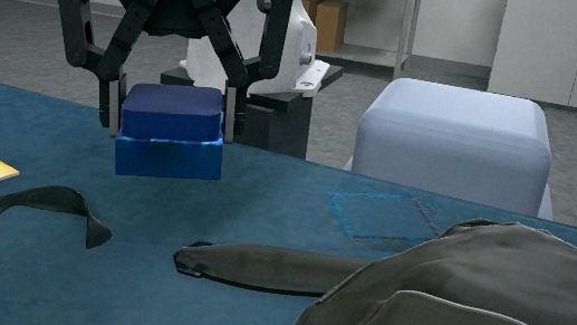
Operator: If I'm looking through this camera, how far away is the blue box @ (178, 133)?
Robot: about 354 mm
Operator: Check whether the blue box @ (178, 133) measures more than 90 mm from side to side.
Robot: no
